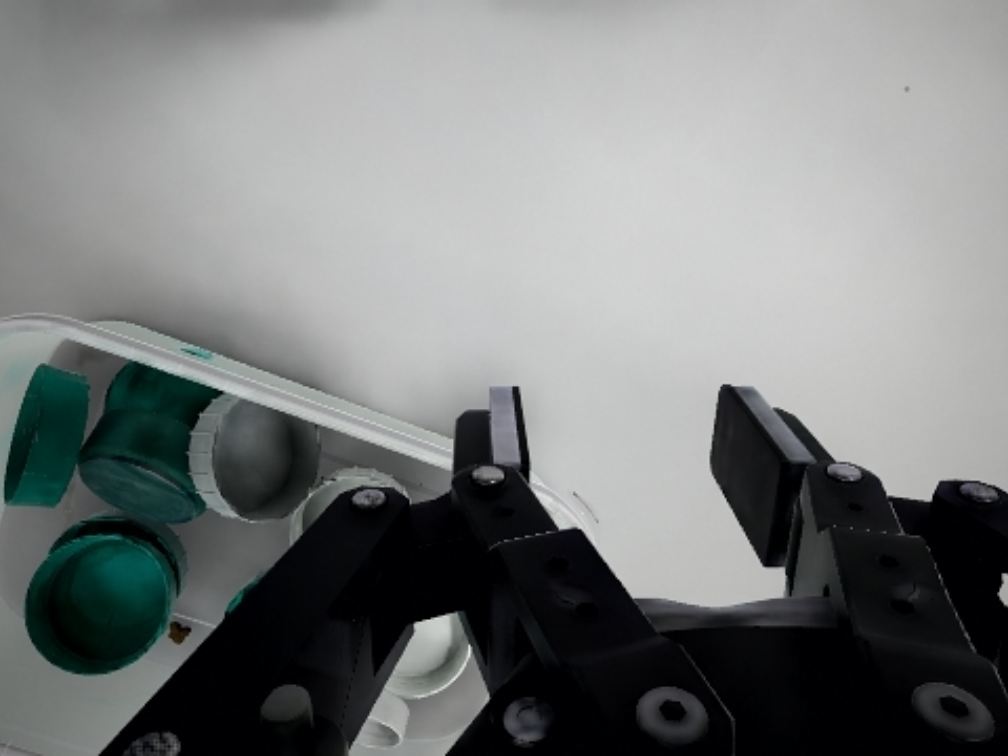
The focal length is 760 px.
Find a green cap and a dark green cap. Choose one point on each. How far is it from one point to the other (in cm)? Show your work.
Green cap: at (110, 599), depth ≈ 23.4 cm
Dark green cap: at (156, 450), depth ≈ 20.6 cm
Difference in the image plane ≈ 5.6 cm
Depth difference = 23.4 - 20.6 = 2.8 cm
Distance = √(difference in the image plane² + depth difference²) = √(5.6² + 2.8²) = 6.3 cm
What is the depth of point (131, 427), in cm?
20.8
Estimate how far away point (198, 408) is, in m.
0.237
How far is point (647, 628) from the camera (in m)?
0.081
